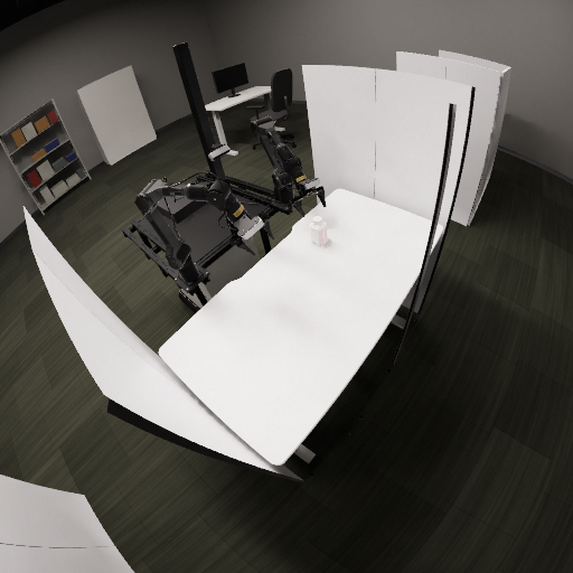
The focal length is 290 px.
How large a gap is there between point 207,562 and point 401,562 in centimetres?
96.3

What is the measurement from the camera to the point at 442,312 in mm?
1722

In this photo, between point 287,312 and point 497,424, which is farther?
point 497,424

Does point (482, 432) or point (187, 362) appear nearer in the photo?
point (187, 362)

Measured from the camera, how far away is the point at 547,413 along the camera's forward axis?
1.118 m

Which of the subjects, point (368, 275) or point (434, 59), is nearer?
point (368, 275)

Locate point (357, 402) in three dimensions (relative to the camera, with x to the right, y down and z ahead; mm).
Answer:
(388, 633, 1458)

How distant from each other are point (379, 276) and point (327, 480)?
3.383ft

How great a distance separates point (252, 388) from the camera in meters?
0.837

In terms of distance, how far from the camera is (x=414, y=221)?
1224 millimetres

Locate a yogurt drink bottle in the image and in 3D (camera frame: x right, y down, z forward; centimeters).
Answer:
(321,229), at (14.0, -22.5, 112.6)

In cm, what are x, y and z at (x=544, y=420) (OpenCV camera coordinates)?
(154.8, 80.3, 110.2)

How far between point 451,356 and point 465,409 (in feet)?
1.121

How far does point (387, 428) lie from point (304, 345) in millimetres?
849

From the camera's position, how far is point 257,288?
1094mm

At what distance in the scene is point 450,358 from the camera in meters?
1.512

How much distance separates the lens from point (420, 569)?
2.620 ft

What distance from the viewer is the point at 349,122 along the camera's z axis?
46.40 inches
